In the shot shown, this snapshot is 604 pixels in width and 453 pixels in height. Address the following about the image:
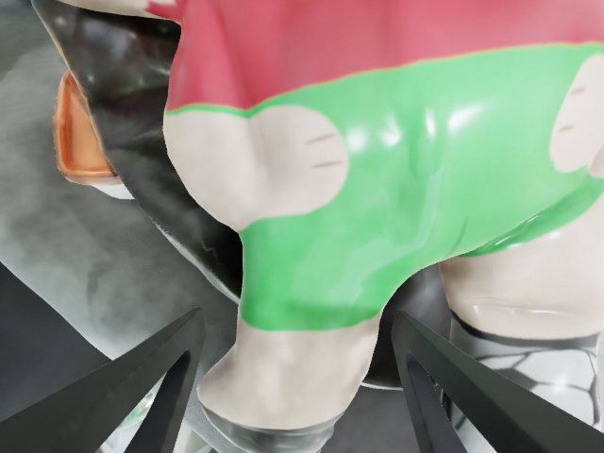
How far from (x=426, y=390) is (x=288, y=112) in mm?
95

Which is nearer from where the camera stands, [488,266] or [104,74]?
[488,266]

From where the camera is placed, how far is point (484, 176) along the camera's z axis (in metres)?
0.07

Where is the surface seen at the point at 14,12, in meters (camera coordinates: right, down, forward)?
(-0.323, -0.241, 0.296)

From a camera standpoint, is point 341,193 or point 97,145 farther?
point 97,145

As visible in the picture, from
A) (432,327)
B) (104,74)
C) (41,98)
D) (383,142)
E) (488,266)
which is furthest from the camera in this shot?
(41,98)

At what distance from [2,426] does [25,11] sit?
0.46m

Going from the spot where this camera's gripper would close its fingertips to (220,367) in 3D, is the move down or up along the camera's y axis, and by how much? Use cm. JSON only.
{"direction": "down", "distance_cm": 2.0}

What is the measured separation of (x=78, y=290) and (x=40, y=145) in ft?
0.44

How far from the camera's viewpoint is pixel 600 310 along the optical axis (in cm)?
9.7

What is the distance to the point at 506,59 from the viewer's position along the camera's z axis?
0.185 feet

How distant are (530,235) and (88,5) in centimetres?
17.2

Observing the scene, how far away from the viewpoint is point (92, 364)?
1.308 ft

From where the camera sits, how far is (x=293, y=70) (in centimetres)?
6.3

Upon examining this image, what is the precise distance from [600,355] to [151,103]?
31.7 cm

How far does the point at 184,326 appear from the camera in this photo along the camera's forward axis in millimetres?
86

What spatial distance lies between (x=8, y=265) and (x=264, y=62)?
0.27 m

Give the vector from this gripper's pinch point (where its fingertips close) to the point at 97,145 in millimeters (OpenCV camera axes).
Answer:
(-138, -92, 75)

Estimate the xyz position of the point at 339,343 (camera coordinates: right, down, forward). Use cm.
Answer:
(1.2, 3.9, 8.8)

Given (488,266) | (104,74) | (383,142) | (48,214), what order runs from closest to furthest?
(383,142), (488,266), (104,74), (48,214)

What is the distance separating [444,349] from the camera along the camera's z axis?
7.3 cm

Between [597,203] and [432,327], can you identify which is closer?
[597,203]

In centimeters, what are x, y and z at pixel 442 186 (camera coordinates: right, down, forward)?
(3.4, -1.0, 6.4)

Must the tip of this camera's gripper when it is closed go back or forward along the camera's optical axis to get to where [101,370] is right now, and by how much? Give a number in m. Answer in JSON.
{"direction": "back", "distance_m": 0.043}

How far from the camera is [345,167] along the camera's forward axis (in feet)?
0.22

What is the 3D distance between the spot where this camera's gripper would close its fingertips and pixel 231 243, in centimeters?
4.9

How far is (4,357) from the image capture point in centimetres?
37.5
